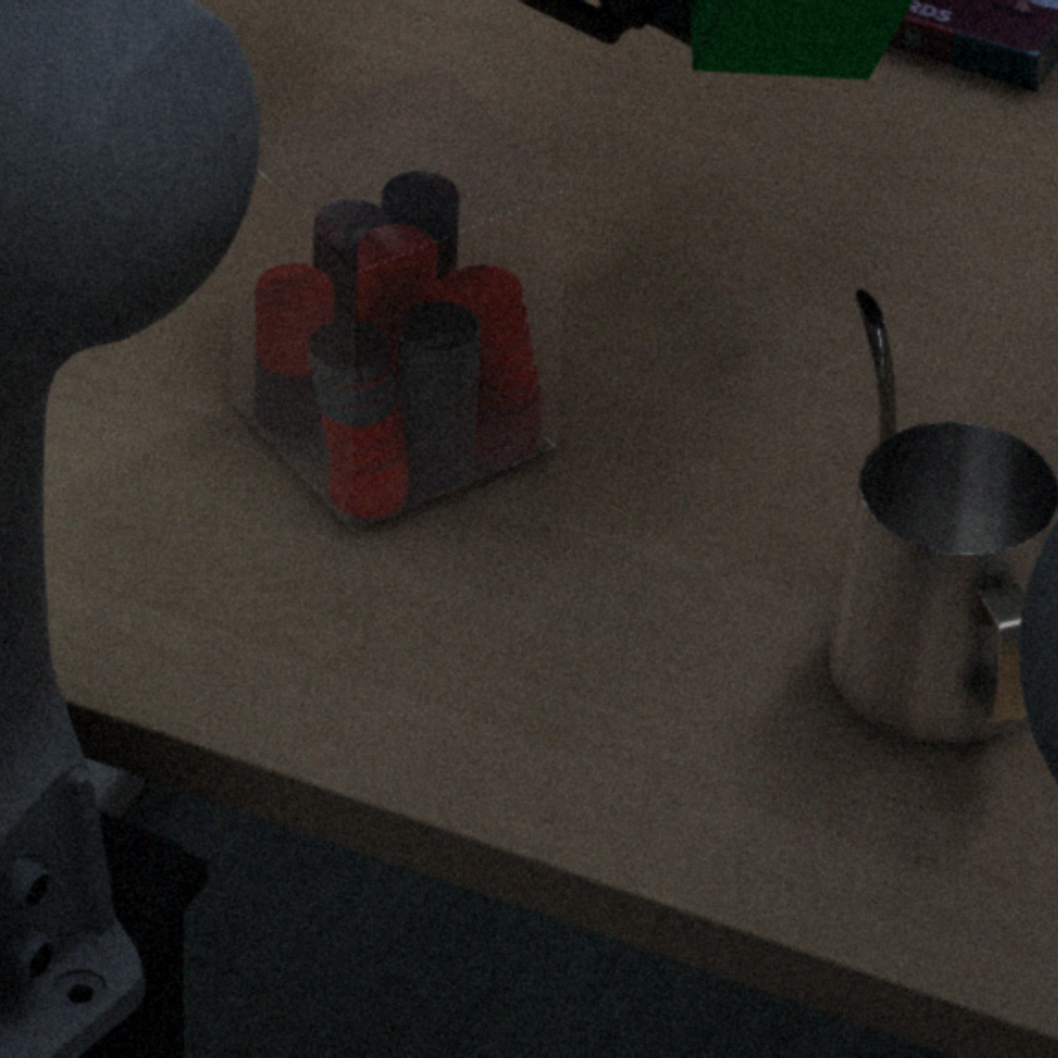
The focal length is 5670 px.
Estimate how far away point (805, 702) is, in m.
1.86
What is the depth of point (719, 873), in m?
1.80
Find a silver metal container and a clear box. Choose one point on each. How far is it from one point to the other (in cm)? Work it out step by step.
Silver metal container: pixel (919, 605), depth ≈ 180.8 cm
Clear box: pixel (349, 236), depth ≈ 184.8 cm
Offset across the image ≈ 21.8 cm
Depth offset = 184.8 - 180.8 = 4.0 cm
Total distance = √(offset across the image² + depth offset²) = √(21.8² + 4.0²) = 22.2 cm
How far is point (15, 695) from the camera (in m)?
1.68
